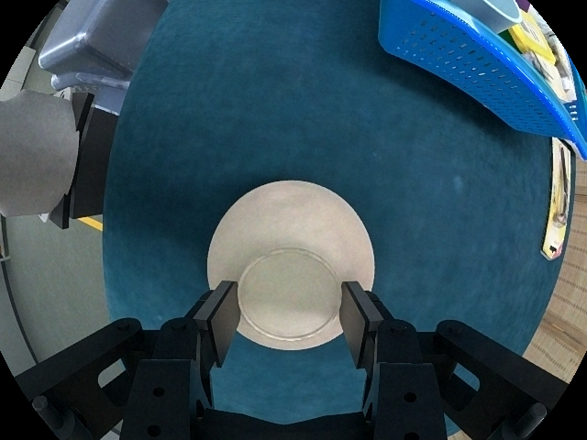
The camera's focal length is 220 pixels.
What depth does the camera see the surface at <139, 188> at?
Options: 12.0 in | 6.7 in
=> 6.7 in
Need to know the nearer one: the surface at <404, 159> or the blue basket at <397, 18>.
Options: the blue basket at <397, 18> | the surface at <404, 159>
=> the blue basket at <397, 18>
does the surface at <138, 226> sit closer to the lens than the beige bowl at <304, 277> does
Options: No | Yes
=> No
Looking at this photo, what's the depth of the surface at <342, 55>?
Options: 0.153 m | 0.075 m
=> 0.153 m
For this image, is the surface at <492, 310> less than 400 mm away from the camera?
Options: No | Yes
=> Yes
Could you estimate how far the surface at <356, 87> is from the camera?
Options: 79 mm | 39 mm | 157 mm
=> 157 mm
